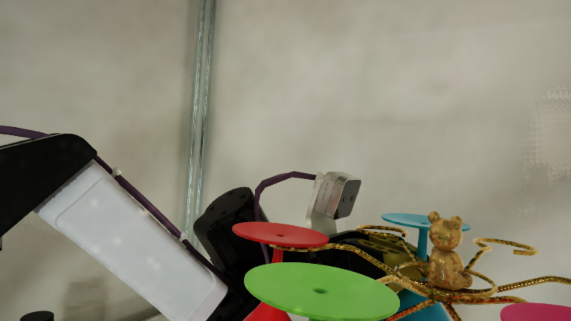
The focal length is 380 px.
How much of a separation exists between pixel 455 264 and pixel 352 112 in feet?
1.68

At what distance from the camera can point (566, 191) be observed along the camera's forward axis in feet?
1.83

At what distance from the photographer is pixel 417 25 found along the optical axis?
2.230 feet

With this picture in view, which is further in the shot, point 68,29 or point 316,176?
point 68,29

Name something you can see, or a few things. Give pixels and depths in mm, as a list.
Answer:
- green wine glass [359,302]: 176 mm
- red wine glass [309,238]: 295 mm
- gold wine glass rack [442,287]: 263 mm
- blue wine glass [413,222]: 342 mm

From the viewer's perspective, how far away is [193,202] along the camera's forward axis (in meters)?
0.94

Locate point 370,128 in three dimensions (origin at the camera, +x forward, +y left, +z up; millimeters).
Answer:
(724, -161, 60)

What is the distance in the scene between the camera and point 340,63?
2.497 feet

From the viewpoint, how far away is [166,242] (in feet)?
1.11

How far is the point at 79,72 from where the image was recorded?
0.72m

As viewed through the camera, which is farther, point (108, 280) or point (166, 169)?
point (166, 169)

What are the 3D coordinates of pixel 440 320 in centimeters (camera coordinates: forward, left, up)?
(32.2, -13.1, -13.5)

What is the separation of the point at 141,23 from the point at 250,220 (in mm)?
629

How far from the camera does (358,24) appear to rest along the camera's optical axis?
74.1 cm

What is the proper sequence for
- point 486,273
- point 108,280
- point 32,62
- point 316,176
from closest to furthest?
1. point 316,176
2. point 486,273
3. point 32,62
4. point 108,280

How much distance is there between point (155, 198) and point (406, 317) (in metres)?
0.70

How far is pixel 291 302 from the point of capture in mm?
162

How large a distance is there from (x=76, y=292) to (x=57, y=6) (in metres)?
0.54
